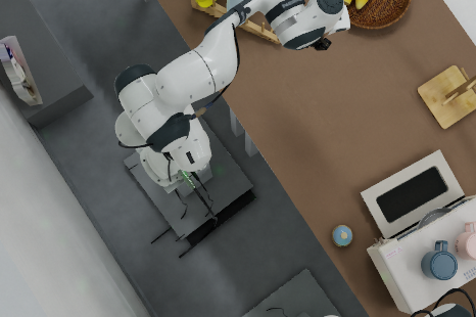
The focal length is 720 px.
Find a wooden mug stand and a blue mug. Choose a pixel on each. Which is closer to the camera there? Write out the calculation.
Wooden mug stand: at (444, 90), depth ≈ 235.4 cm
Blue mug: at (446, 270), depth ≈ 196.1 cm
Comparison: 196.1 < 235.4
Answer: blue mug
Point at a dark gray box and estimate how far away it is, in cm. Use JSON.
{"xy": [47, 76], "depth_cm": 276.3}
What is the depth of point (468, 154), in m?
2.337
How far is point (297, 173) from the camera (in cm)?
225.4
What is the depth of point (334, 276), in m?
2.935
